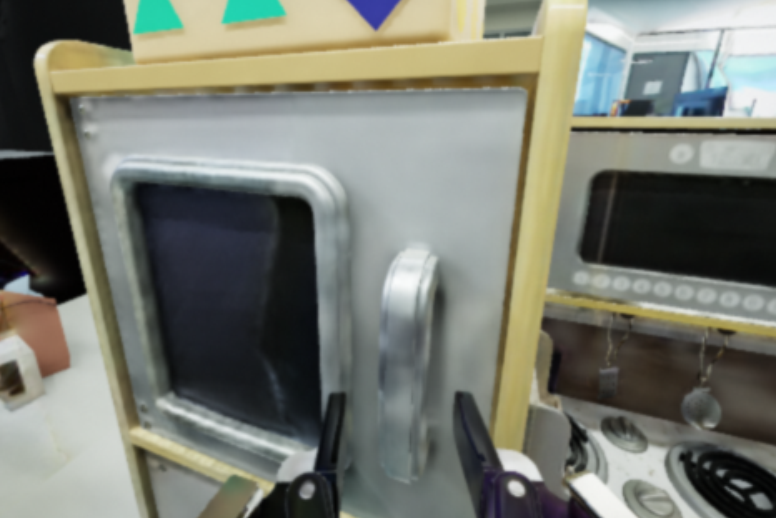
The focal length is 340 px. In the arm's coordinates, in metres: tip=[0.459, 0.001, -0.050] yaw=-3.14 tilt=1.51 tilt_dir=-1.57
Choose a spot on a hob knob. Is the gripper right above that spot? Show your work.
Hob knob: at (660, 508)
Spot straight below the gripper: (398, 458)
Gap right in the picture: about 0.302 m
Gap up in the picture: about 0.156 m, after correcting for the viewing angle (in raw pixels, the point is below the landing spot)
Picture right, in the arm's axes = (cos(yaw), sin(yaw)) = (cos(-3.14), sin(-3.14)) = (-1.000, -0.002)
Picture up, in the arm's axes = (-sin(yaw), cos(yaw)) = (0.002, -1.000)
Move = gap right * picture right + gap up * picture up = 0.302 * (-1.000, -0.002) + 0.156 * (0.002, -1.000) = (-0.302, -0.157) m
New position = tip + move = (0.459, 0.001) + (-0.302, -0.157) = (0.157, -0.156) m
Length of the move = sqrt((-0.302)^2 + (-0.157)^2) = 0.340 m
Lined up (within 0.02 m)? 0.340 >= 0.02, so no
